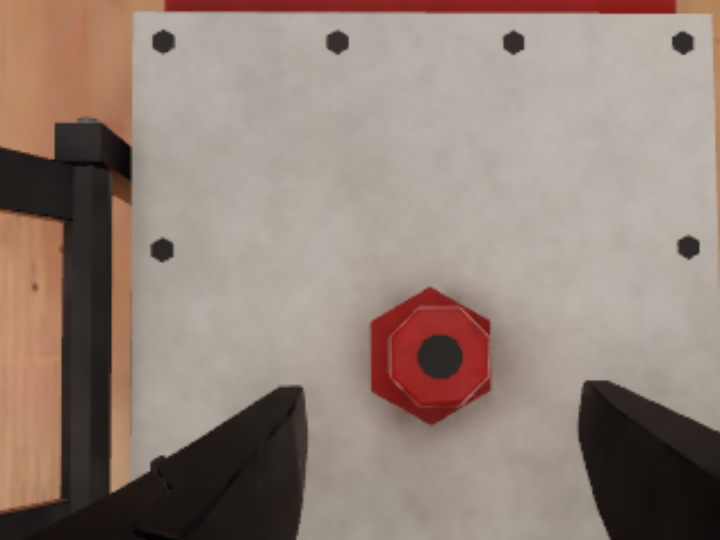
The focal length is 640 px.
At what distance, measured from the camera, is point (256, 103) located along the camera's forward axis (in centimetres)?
15.0

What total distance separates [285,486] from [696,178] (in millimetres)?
115

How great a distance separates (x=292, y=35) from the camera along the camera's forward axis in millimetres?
152

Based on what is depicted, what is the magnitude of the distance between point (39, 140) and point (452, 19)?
16.1cm

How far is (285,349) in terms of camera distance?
14.2cm

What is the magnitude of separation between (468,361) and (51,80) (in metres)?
0.200

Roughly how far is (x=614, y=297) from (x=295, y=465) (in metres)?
0.085

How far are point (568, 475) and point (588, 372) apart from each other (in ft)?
0.076

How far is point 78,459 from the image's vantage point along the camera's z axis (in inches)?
5.27

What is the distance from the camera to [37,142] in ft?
0.789

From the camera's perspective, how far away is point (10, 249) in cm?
23.6

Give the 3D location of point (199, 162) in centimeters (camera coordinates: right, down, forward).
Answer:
(-3.5, -2.3, 14.9)

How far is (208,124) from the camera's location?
0.150 m

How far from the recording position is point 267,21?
0.500 feet

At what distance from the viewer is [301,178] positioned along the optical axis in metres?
0.147

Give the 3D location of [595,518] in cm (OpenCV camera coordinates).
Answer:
(5.3, 5.6, 13.4)

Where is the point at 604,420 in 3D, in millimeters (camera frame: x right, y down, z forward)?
(37, 23, 91)
